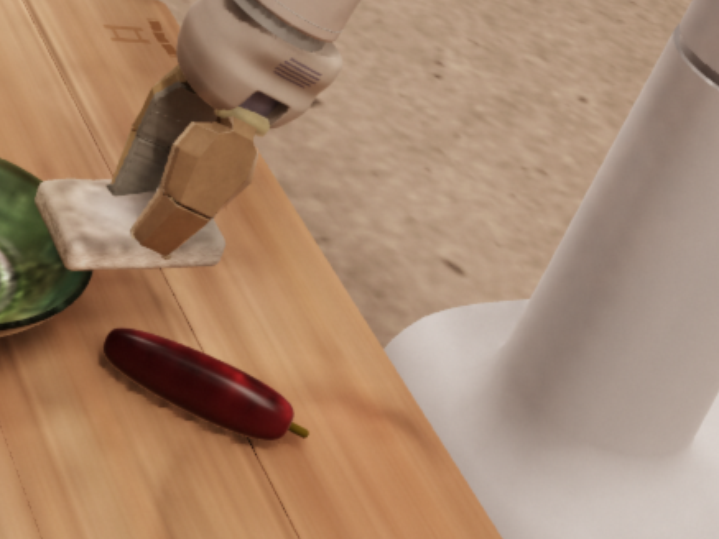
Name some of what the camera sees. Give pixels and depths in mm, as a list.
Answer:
- white sponge [83,206]: 983 mm

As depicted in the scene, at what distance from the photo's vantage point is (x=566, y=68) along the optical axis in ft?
9.069

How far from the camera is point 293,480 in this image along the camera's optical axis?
100.7 cm

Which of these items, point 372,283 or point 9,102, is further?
point 372,283

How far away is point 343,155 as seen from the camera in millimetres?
2272

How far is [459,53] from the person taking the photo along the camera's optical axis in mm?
2668

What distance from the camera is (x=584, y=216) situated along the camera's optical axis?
4.306 feet

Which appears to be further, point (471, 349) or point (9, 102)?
point (471, 349)

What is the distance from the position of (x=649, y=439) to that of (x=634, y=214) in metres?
0.206

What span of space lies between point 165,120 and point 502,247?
49.84 inches

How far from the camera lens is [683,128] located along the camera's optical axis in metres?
1.210

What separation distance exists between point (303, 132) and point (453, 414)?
91.8 cm

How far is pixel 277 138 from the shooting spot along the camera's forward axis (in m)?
2.245

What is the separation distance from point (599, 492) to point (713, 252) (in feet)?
0.799

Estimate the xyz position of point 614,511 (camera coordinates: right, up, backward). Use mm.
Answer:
(212, -202, -1361)

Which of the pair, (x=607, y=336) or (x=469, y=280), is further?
(x=469, y=280)

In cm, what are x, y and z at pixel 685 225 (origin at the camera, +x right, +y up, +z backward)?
(24.5, 3.3, -123.3)

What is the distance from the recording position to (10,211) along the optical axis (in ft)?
3.565
